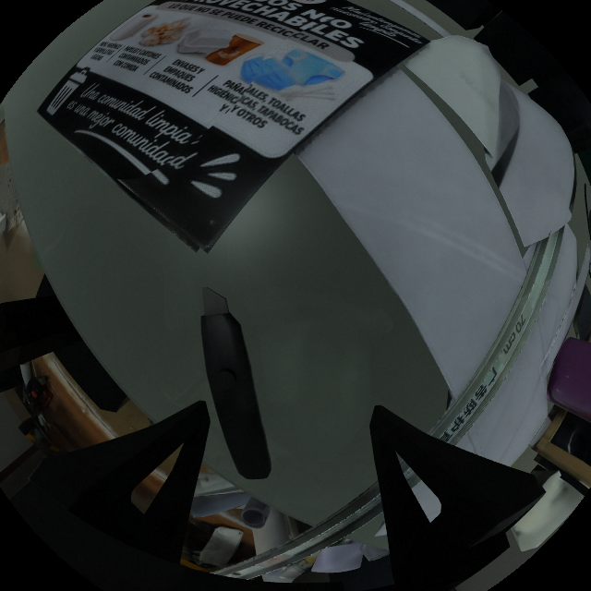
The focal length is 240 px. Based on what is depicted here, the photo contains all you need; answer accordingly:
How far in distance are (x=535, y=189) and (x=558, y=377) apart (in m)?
0.233

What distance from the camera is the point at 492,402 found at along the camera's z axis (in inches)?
6.59

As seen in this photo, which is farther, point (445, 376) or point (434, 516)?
point (434, 516)

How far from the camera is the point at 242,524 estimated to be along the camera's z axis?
1046mm

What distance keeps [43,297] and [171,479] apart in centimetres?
79.6

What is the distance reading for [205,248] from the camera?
0.130 meters

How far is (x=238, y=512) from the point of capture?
1032 mm

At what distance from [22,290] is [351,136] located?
1.843m

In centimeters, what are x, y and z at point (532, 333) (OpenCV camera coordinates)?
(24.9, 4.0, 16.6)

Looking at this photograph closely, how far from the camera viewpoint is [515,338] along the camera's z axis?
0.528ft

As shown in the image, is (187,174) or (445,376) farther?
(445,376)

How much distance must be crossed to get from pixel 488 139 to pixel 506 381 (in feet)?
0.752

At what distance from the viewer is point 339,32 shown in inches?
4.74

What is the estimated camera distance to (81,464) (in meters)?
0.032

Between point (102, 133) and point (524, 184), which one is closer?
point (102, 133)

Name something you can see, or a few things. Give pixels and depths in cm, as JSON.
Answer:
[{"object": "long silver metal ruler", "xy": [547, 260], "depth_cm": 15.9}, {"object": "curled white paper sheet", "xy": [524, 152], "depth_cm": 13.5}, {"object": "wide white paper sheet", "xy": [473, 247], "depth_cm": 14.9}, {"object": "black printed poster", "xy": [112, 122], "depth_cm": 11.6}]

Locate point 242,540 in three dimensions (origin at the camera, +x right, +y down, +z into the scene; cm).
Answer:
(-38.0, 175.3, 106.8)

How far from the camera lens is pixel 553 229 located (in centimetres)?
14.7
